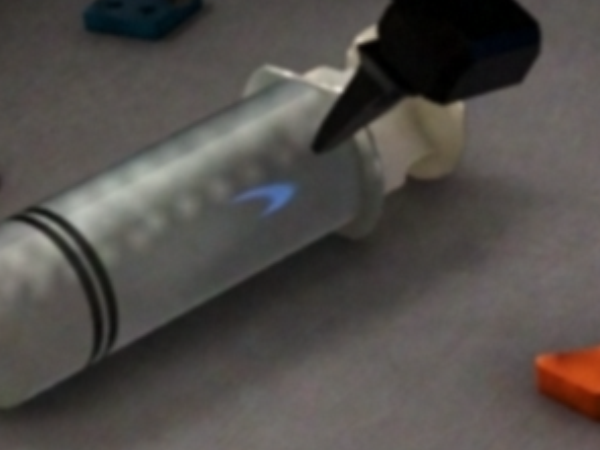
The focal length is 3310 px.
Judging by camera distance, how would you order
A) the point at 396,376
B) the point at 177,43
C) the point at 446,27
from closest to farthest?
the point at 446,27, the point at 396,376, the point at 177,43

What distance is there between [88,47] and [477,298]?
0.348m

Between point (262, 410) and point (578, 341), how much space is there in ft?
0.434

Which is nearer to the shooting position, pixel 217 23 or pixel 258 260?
pixel 258 260

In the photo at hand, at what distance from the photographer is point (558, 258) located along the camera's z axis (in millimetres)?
1398

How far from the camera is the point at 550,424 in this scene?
4.184 feet

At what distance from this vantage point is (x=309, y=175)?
1.383 metres

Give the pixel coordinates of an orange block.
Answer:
(594, 386)

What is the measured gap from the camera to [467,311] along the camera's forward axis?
1364 millimetres

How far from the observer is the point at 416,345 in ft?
4.401

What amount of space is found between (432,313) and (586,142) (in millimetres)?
168

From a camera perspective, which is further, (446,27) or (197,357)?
(197,357)

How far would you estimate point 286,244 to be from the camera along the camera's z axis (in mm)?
1386

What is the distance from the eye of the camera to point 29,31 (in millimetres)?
1672

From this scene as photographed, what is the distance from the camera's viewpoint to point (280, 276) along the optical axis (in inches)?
55.38

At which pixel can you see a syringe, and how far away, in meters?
(41, 296), 1.296 meters

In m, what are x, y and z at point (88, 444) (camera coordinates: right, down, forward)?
(-0.083, 0.086, 1.295)

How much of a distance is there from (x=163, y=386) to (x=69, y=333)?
4.9 cm

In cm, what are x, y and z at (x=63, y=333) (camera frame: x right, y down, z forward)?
(-9.3, 4.3, 130.3)

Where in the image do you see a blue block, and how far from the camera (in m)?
[146,5], 1.660 m
